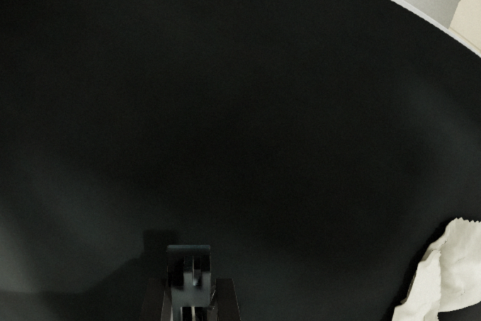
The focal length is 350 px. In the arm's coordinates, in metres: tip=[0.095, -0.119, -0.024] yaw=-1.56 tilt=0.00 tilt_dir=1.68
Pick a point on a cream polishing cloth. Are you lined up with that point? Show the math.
Cream polishing cloth: pixel (464, 254)
Spot straight below the gripper: (193, 263)
Error right in the picture ≈ 0.155 m
Error up in the picture ≈ 0.002 m
Picture right, in the arm's axes = (cos(yaw), sin(yaw)) = (cos(-1.56), sin(-1.56)) = (0.011, -1.000)
Picture up, in the arm's axes = (-sin(yaw), cos(yaw)) = (1.000, 0.011)
Move = error right × picture right + error up × picture up = 0.155 × (0.011, -1.000) + 0.002 × (1.000, 0.011) = (0.004, -0.155) m
Target = tip + move = (0.095, -0.119) + (0.004, -0.155) = (0.099, -0.274) m
Length of the move = √(0.004² + (-0.155)²) = 0.155 m
Lined up (within 0.02 m)? 0.155 ≥ 0.02, so no
